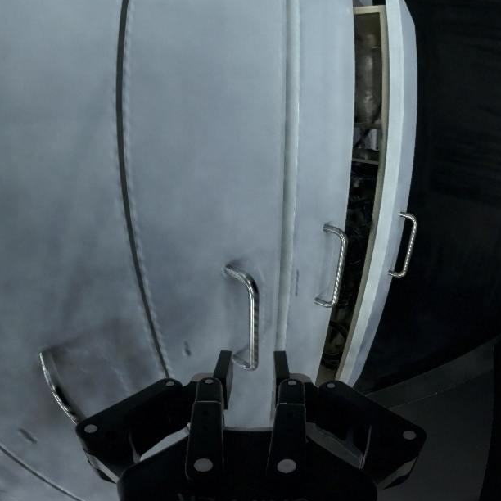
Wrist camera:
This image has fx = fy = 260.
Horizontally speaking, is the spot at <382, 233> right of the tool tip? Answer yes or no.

yes

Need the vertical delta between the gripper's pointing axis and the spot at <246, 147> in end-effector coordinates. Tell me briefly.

I'd say 148 mm up.

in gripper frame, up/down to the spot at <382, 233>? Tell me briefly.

Nudge it 85 mm up.

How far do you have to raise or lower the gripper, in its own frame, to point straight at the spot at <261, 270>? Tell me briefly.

Should be 51 mm up.

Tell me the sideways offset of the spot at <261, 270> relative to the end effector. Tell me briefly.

6 mm right, roughly.

